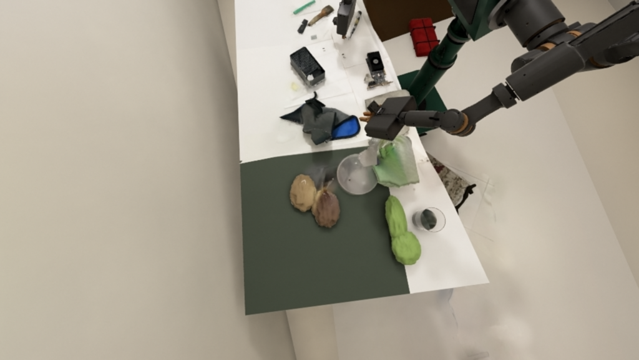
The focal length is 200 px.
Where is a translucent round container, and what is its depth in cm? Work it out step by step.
Pixel: (356, 170)
Opposite edges: (346, 156), (364, 193)
Apparent size = √((364 − 346)² + (193 − 156)²) = 41 px
Physical size ≈ 15.6 cm
Distance from the camera = focal length × physical size / apparent size = 200 × 15.6 / 41 = 76.1 cm
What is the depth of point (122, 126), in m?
0.490
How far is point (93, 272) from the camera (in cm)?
34.8
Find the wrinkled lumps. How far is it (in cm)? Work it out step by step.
Pixel: (322, 209)
Opposite edges: (292, 184), (338, 218)
Apparent size = √((338 − 292)² + (218 − 184)²) = 57 px
Physical size ≈ 22.5 cm
Distance from the camera = focal length × physical size / apparent size = 200 × 22.5 / 57 = 78.9 cm
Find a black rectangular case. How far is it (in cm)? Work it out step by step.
Pixel: (304, 56)
Opposite edges: (295, 51), (319, 83)
Apparent size = √((319 − 295)² + (83 − 51)²) = 40 px
Physical size ≈ 18.0 cm
Distance from the camera = focal length × physical size / apparent size = 200 × 18.0 / 40 = 90.0 cm
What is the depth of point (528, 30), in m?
0.602
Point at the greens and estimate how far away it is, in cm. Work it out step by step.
Pixel: (406, 249)
Opposite edges: (386, 201), (413, 264)
Apparent size = √((413 − 386)² + (264 − 201)²) = 69 px
Physical size ≈ 23.6 cm
Distance from the camera = focal length × physical size / apparent size = 200 × 23.6 / 69 = 68.4 cm
